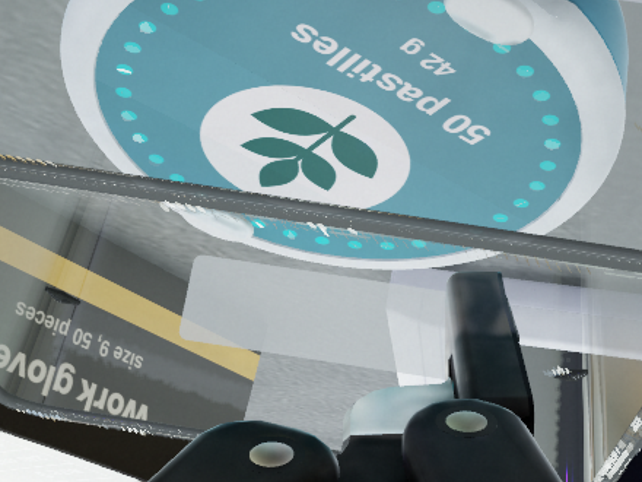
front-most of the surface at <133, 443>, the surface at <461, 473> ... the surface at <461, 473>
the surface at <518, 373> depth ... 5.5 inches
viewer distance to the surface at <498, 335> ... 5.8 inches
the surface at <329, 256> depth from viewpoint ... 8.3 inches
the surface at <80, 452> → the surface at <133, 443> length ... 0.7 inches
the surface at <461, 473> ↔ the surface at <482, 311> distance ... 1.6 inches
viewer distance to the surface at <80, 452> ... 13.9 inches
